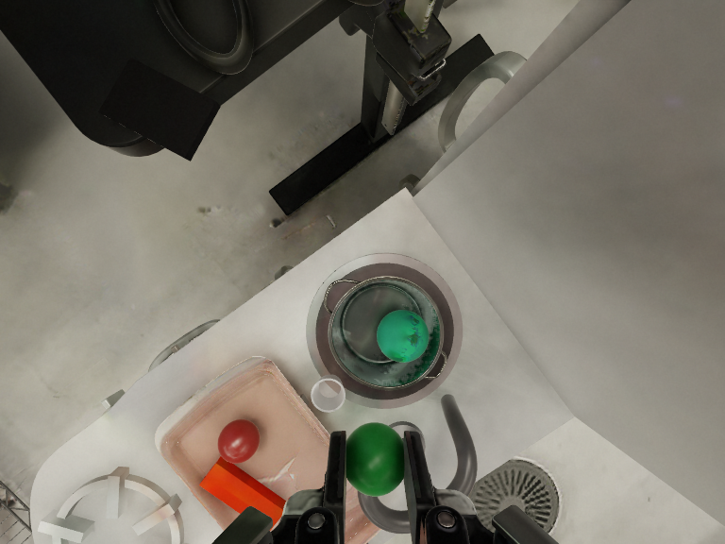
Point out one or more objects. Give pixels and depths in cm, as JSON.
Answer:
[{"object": "green ball-shaped toy", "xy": [377, 462], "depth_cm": 14.0}, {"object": "green ball", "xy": [396, 338], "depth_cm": 37.7}, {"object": "toy tomato", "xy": [239, 442], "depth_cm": 34.0}]

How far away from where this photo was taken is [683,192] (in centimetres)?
10.5

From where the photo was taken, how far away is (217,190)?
86.4cm

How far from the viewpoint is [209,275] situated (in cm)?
87.4

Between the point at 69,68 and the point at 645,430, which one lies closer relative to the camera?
the point at 69,68

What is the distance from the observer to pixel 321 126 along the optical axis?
2.827ft

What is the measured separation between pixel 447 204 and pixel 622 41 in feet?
0.674

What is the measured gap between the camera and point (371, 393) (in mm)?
405

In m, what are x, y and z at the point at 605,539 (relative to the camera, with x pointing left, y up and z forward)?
(-0.628, -0.692, 0.932)

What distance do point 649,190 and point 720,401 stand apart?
0.365 feet

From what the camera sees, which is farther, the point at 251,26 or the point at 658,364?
the point at 658,364

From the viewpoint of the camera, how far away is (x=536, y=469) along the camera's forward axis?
917 millimetres

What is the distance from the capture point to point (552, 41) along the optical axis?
0.121m

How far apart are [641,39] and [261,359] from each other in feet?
1.162

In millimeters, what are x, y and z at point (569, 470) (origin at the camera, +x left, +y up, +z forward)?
(-529, -507, 921)

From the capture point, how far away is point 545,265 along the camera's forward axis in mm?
216

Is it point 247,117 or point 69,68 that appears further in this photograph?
point 247,117

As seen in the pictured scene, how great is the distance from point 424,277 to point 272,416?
21.8 cm
